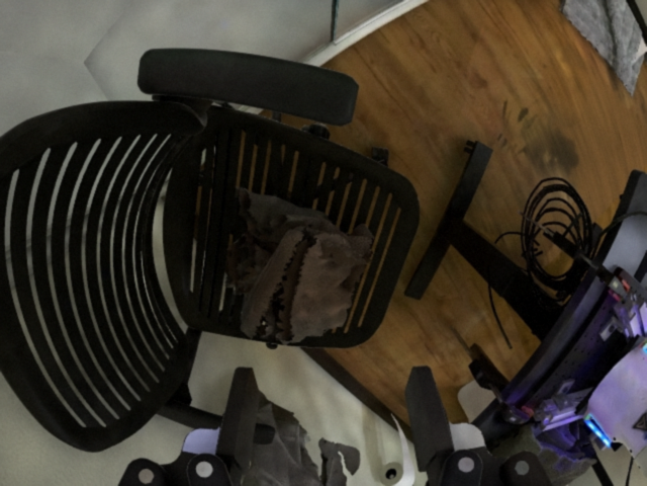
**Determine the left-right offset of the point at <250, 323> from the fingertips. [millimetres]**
105 mm left

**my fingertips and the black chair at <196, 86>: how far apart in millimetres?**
276 mm

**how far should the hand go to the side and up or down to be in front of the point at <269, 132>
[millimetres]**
96 mm left, then 41 mm up

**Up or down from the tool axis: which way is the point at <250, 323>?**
down

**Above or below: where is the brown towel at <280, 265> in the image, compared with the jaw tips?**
above

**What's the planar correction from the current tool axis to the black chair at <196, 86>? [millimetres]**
128 mm left, then 118 mm up

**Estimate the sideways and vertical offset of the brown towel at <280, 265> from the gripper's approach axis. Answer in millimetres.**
62 mm left, then 114 mm down

